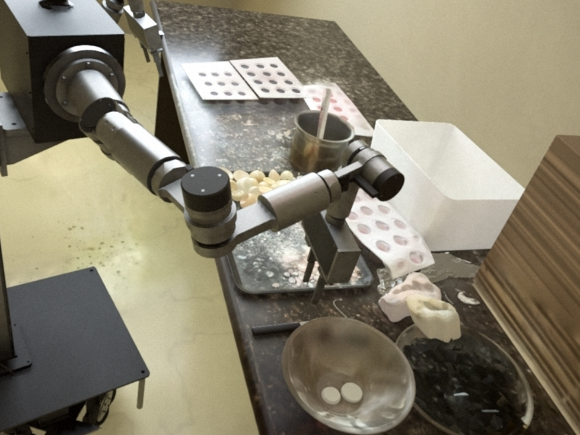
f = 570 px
Identify the one closer to the camera: the pale yellow mould at (442, 316) or the white mould sheet at (223, 78).
Answer: The pale yellow mould.
How far is the pale yellow mould at (442, 316) located from the white mould sheet at (223, 78)? Round it.
Answer: Looks like 112 cm.
At what distance from the camera does the knife at (295, 324) appear? Round it.
Answer: The camera is 114 cm from the knife at (295, 324).
